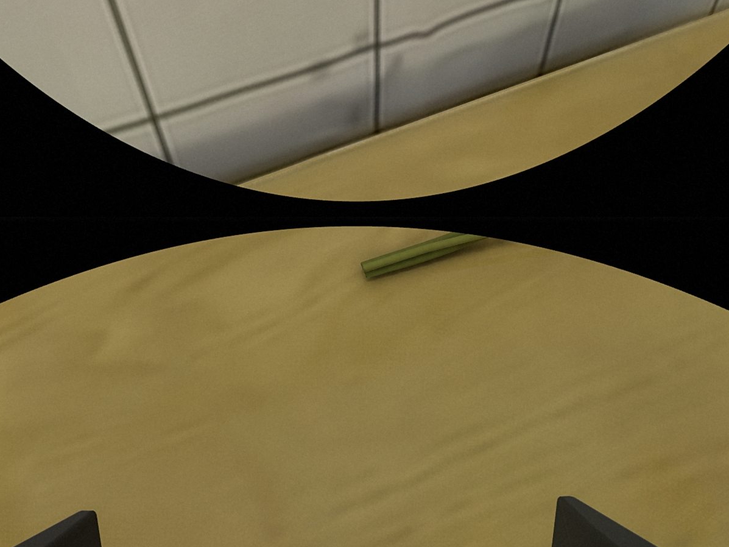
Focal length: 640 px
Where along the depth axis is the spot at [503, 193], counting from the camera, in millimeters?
It's roughly 18 millimeters from the lens.

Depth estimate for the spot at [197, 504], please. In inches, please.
Roughly 8.8 inches from the viewpoint.

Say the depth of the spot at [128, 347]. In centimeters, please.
Close to 26.1 centimeters.

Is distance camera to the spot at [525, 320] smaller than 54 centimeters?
Yep.

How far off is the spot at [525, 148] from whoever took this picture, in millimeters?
330 millimeters from the camera.

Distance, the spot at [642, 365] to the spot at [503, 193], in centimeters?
About 26.3 centimeters, straight-line.

